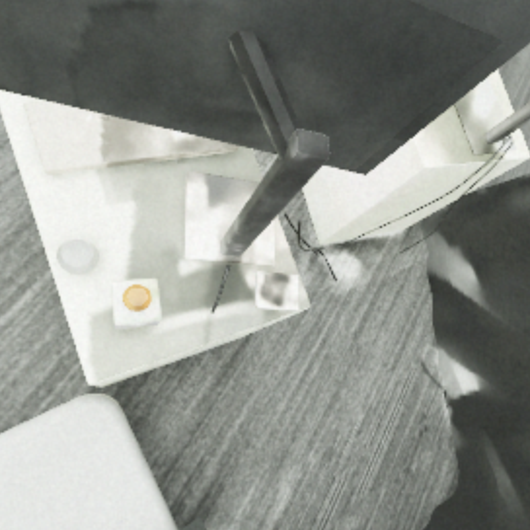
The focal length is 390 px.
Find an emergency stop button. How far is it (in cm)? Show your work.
Pixel: (129, 306)
Opposite edges: (113, 305), (159, 301)
Apparent span = sqrt((159 - 113)**2 + (305 - 301)**2) = 46 px
Real span ~ 6.6 cm
Depth = focal length * real span / apparent span = 390 * 6.6 / 46 = 56.0 cm
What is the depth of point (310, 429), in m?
1.258
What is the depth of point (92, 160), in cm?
65.0
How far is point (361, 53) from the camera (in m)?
0.425
